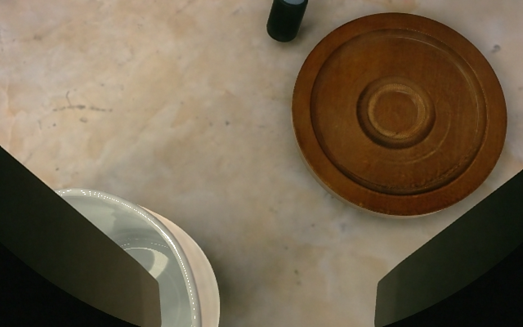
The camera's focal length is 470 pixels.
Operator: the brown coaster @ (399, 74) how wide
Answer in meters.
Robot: A gripper closing on the brown coaster @ (399, 74) needs an opening of about 0.111 m.
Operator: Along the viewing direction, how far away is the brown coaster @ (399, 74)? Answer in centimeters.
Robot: From the viewpoint of this photo, the brown coaster @ (399, 74) is 25.3 cm away.
